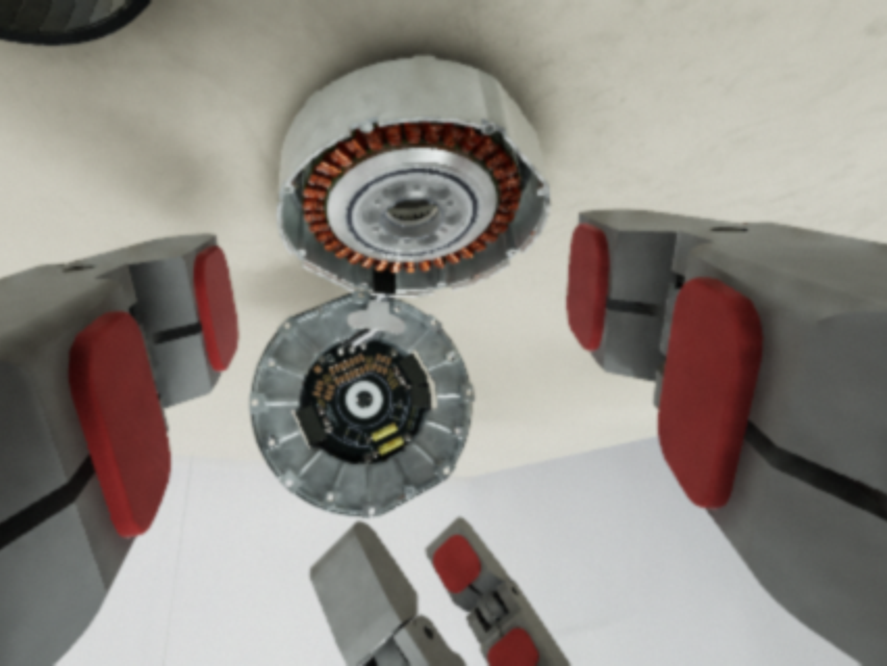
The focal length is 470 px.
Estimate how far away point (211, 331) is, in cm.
11.2
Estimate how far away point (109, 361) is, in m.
0.061
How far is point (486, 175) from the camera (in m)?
0.153
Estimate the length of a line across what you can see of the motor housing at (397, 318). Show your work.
Actual span ≈ 16.2 cm
Endpoints: (372, 517), (432, 56)
Span in pixels = √((432 − 372)² + (517 − 56)²) = 465 px
